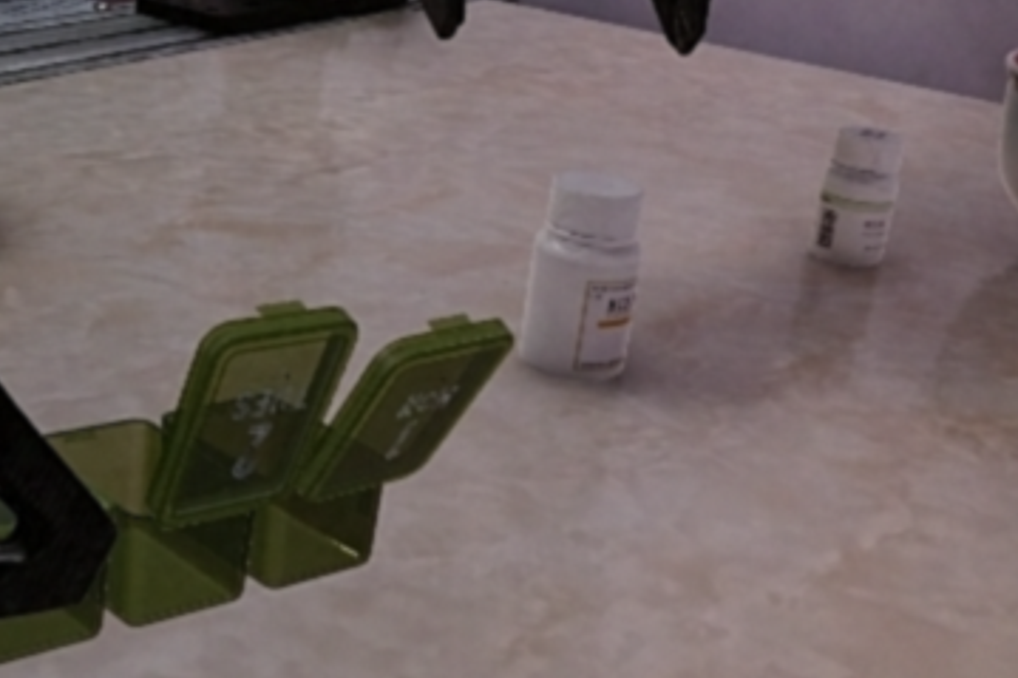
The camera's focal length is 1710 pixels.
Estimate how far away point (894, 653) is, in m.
0.400
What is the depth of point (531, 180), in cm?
74.7
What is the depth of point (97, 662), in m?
0.365
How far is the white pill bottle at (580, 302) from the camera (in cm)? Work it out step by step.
Physical size ≈ 4.5 cm
Opposite edges: (569, 379), (590, 235)
Apparent size = √((590 - 569)² + (379 - 235)²) = 146 px
Distance from the camera = focal length × physical size / apparent size = 1710 × 4.5 / 146 = 52.7 cm
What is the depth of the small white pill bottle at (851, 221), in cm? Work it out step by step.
Physical size ≈ 3.6 cm
Opposite edges: (843, 263), (863, 170)
Apparent size = √((863 - 843)² + (263 - 170)²) = 95 px
Distance from the camera = focal length × physical size / apparent size = 1710 × 3.6 / 95 = 64.8 cm
